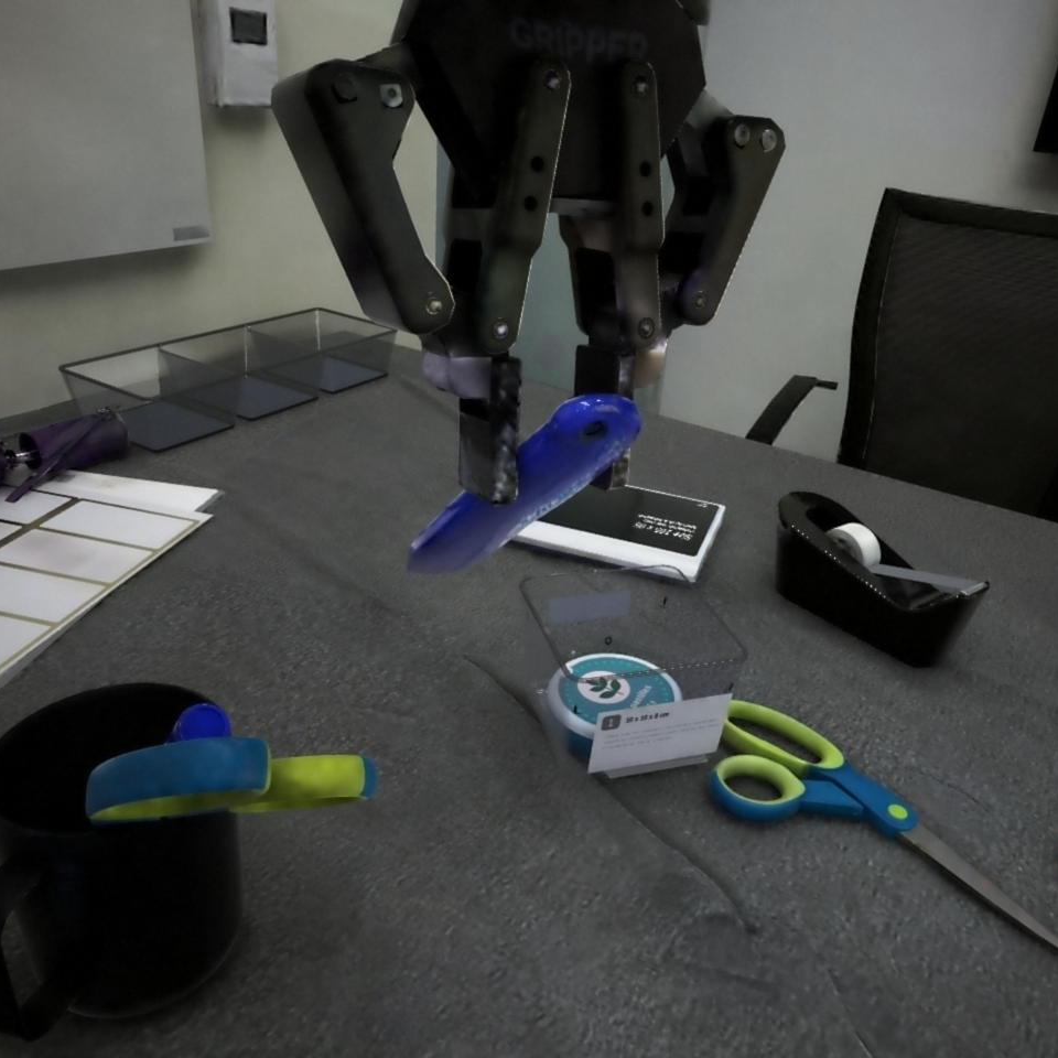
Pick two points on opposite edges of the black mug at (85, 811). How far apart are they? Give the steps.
True size ≈ 12.0 cm
Endpoints: (65, 697), (121, 1016)
Size in the image = sqrt((121 - 65)^2 + (1016 - 697)^2) = 324 px
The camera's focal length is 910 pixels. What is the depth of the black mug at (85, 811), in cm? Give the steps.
Depth = focal length * true size / size in the image = 910 * 12.0 / 324 = 33.7 cm
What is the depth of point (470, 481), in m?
0.248
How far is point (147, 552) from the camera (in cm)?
64.9
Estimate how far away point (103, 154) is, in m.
0.829
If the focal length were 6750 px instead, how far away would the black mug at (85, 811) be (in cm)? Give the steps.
Depth = focal length * true size / size in the image = 6750 * 12.0 / 324 = 250.0 cm
